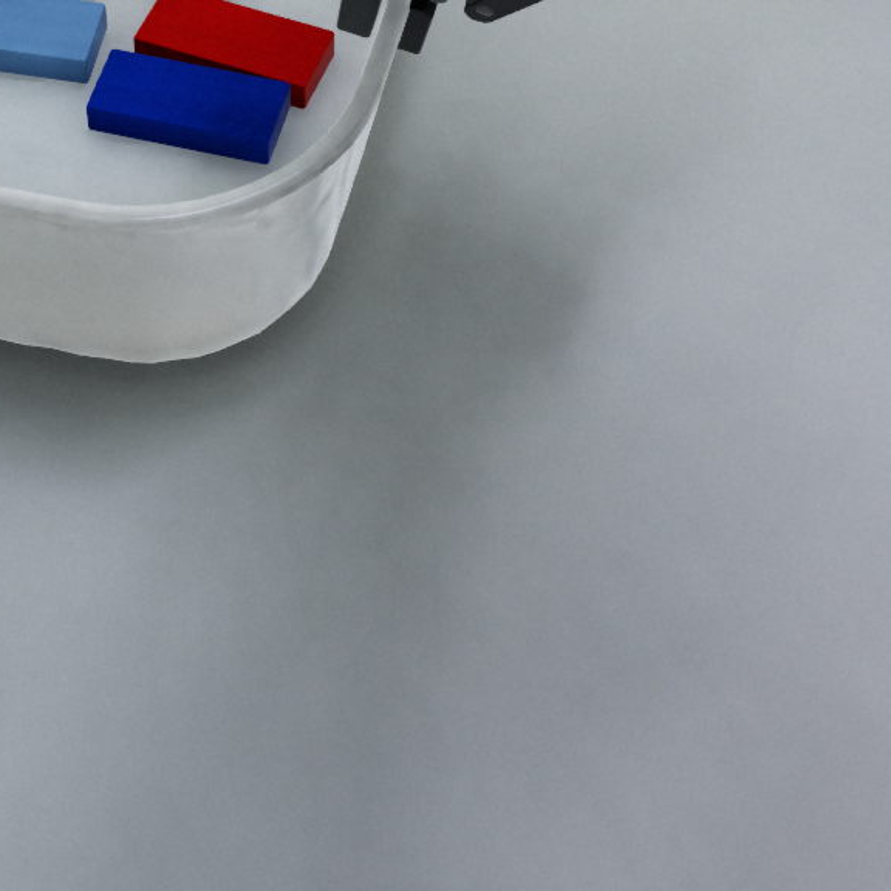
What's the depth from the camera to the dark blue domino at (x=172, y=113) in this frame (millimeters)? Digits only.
529

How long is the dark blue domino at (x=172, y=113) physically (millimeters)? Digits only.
43

